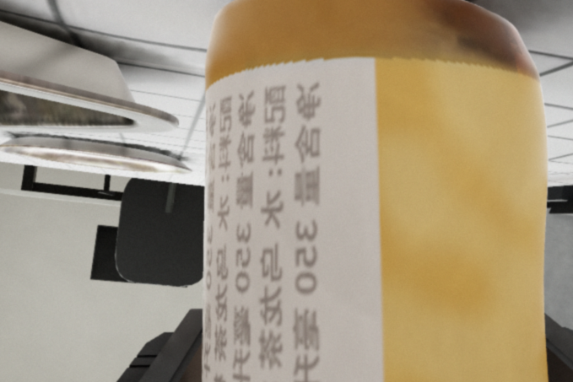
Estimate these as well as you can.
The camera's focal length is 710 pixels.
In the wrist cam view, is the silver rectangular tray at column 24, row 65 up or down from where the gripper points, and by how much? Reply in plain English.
I'd say 5.8 centimetres up.

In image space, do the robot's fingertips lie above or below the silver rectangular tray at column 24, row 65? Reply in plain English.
The robot's fingertips appear below the silver rectangular tray at column 24, row 65 in the frame.

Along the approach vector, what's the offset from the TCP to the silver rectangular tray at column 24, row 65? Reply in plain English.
4.0 centimetres from the fingertips.

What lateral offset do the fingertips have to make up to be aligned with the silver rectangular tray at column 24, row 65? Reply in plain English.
About 8.6 centimetres left.

